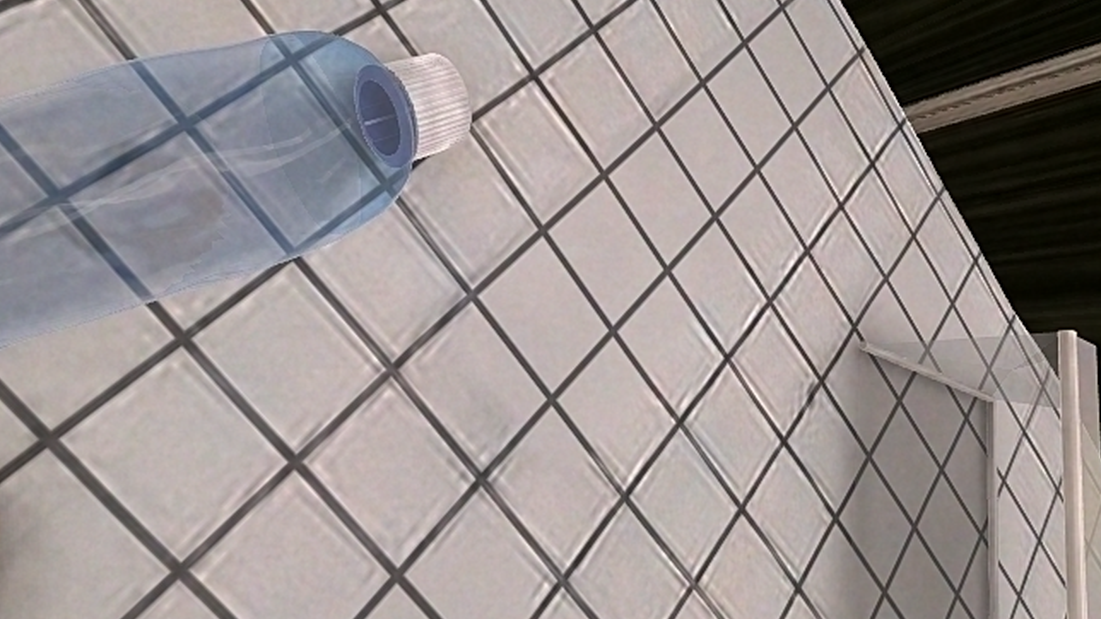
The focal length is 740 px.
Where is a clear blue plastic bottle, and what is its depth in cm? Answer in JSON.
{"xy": [52, 255], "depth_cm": 14.4}
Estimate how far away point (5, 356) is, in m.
0.181
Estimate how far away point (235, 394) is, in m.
0.207
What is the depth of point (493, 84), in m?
0.269
